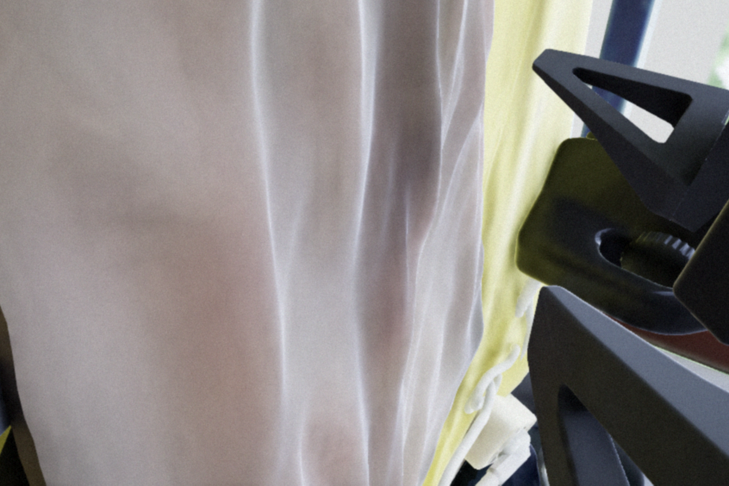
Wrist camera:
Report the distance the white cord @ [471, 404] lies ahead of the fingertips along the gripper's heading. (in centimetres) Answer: 27 centimetres along the approach axis.
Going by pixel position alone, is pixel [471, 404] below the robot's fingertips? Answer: Yes.
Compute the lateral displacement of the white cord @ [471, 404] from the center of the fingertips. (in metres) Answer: 0.11 metres to the right.
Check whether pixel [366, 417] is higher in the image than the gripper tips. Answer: No.
